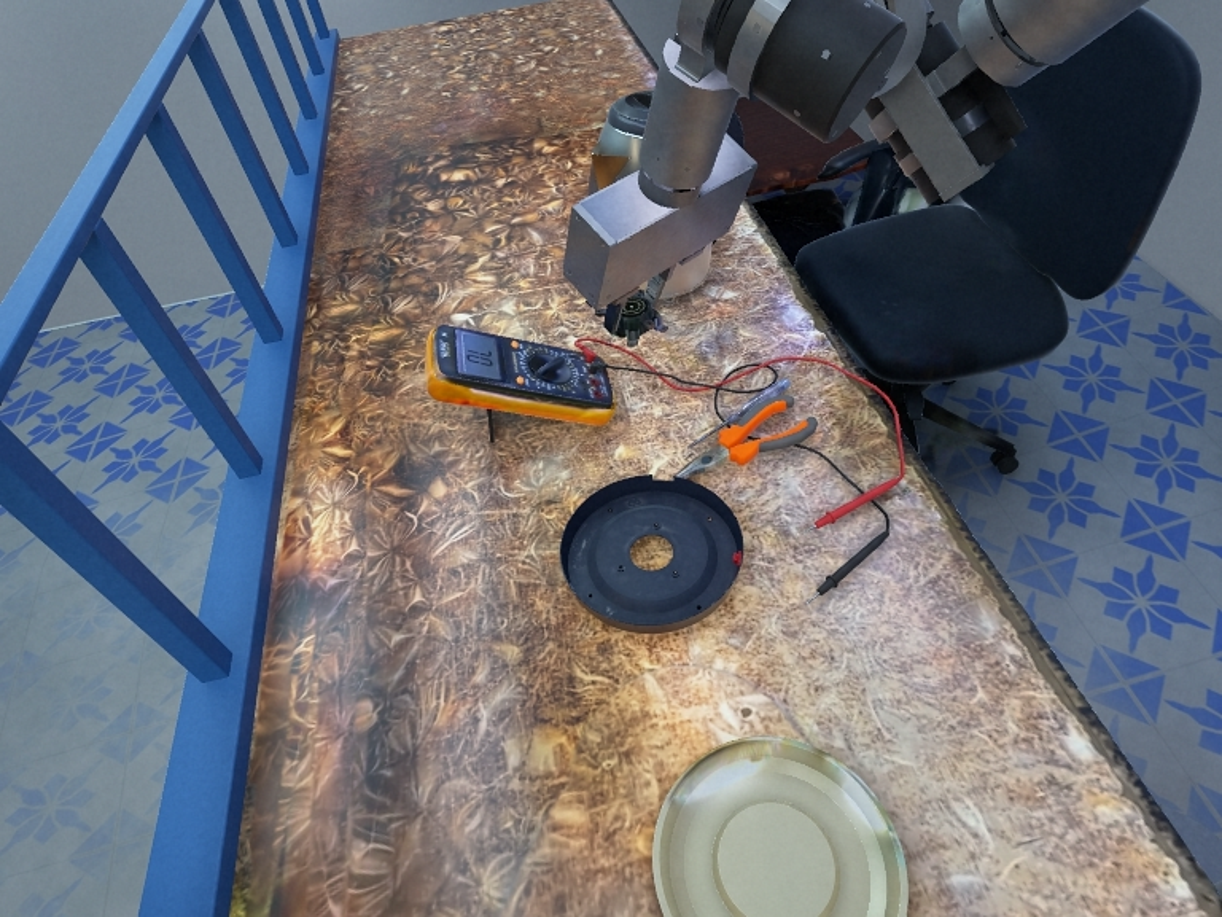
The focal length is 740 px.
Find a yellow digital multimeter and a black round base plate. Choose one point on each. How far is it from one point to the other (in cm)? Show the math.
Yellow digital multimeter: pixel (495, 376), depth ≈ 69.3 cm
Black round base plate: pixel (583, 546), depth ≈ 65.4 cm
Gap in the image plane ≈ 17.6 cm
Depth gap = 69.3 − 65.4 = 3.9 cm
Straight-line distance = √(gap in the image plane² + depth gap²) = √(17.6² + 3.9²) = 18.0 cm
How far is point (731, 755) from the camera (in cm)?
51.1
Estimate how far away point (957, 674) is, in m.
0.545
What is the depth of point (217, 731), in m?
0.550
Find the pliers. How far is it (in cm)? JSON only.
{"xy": [707, 460], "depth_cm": 69.5}
